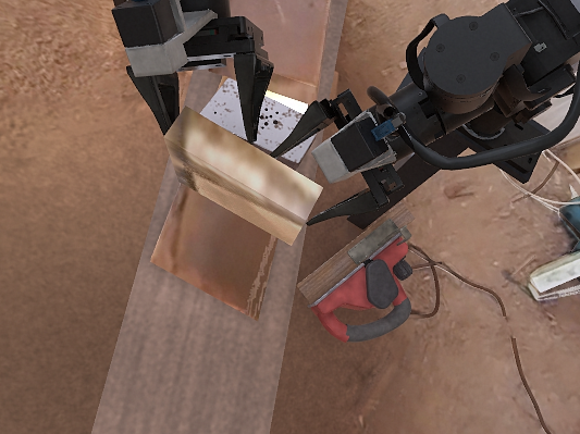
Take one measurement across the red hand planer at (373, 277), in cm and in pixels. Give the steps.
Actual size ≈ 21.9 cm
Endpoints: (347, 244), (406, 319)
Apparent size = √((406 − 347)² + (319 − 244)²) = 95 px
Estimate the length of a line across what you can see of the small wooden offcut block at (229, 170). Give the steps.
Actual size ≈ 13.6 cm
Endpoints: (166, 133), (306, 217)
Apparent size = √((306 − 166)² + (217 − 133)²) = 163 px
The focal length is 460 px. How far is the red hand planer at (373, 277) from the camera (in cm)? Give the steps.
Depth = focal length × actual size / apparent size = 460 × 21.9 / 95 = 106.0 cm
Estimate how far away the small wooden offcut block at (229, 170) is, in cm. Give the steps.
Depth = focal length × actual size / apparent size = 460 × 13.6 / 163 = 38.4 cm
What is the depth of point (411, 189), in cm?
87.7
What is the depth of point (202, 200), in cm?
52.7
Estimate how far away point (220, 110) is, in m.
0.522
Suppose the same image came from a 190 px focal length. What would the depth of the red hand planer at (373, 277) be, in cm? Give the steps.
Depth = focal length × actual size / apparent size = 190 × 21.9 / 95 = 43.8 cm
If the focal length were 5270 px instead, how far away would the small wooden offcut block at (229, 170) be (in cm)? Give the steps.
Depth = focal length × actual size / apparent size = 5270 × 13.6 / 163 = 439.7 cm
